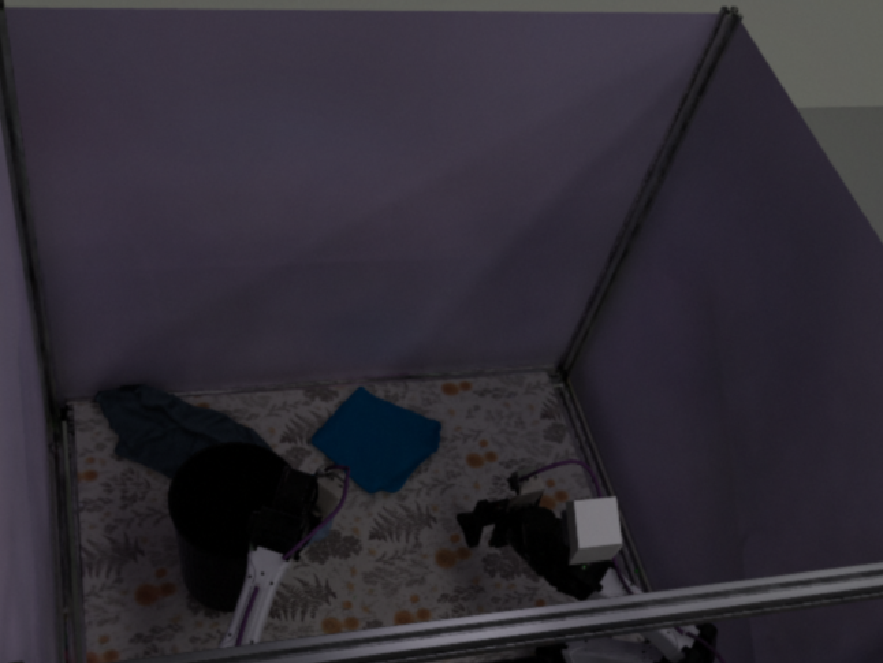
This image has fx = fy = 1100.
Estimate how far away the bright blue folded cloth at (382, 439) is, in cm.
251.4
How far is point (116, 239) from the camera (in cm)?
204.2
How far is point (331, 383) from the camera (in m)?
2.53
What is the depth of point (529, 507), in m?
1.89
